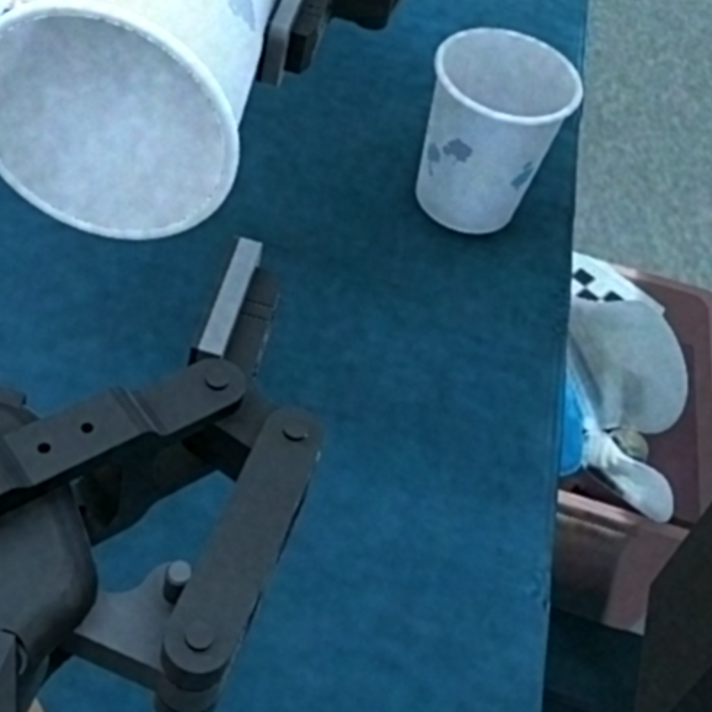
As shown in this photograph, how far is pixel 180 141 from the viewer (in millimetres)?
341

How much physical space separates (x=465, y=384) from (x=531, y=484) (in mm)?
57

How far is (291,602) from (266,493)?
259 millimetres

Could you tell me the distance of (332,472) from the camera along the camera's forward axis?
51.9 cm

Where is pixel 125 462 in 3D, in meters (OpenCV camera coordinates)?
(-0.044, 0.020, 0.229)

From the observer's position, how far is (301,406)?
0.54 metres

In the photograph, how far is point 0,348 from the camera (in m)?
0.53

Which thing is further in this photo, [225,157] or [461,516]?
[461,516]

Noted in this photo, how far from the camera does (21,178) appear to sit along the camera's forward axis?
1.038ft

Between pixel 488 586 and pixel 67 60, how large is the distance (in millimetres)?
277

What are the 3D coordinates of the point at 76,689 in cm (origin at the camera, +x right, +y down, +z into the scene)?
(-10.1, 11.9, 43.8)

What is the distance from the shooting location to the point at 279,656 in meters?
0.46

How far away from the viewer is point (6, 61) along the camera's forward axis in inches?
12.09

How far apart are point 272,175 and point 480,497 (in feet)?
0.69

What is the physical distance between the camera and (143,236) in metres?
0.32

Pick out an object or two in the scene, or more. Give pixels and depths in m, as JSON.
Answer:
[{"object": "white paper cup", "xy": [154, 144], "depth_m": 0.342}]
